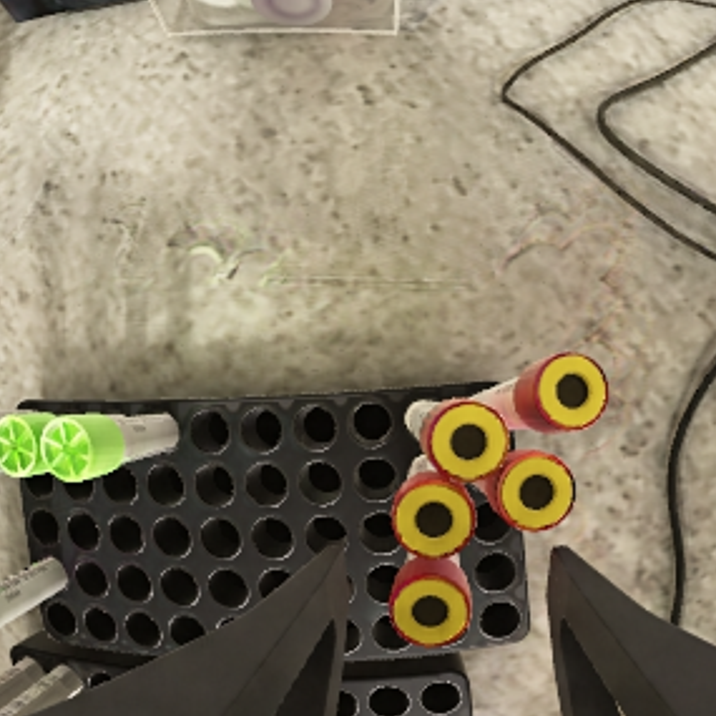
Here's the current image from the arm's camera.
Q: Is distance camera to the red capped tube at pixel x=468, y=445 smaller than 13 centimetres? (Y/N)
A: Y.
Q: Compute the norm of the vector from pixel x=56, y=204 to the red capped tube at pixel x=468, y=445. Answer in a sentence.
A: The red capped tube at pixel x=468, y=445 lies at a distance from pixel x=56, y=204 of about 21.0 centimetres.
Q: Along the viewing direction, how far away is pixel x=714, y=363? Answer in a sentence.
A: The estimated depth of pixel x=714, y=363 from the camera is 19.7 centimetres.
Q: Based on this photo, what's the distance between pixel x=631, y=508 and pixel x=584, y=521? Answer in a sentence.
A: From pixel x=631, y=508 to pixel x=584, y=521 it is 2.0 centimetres.
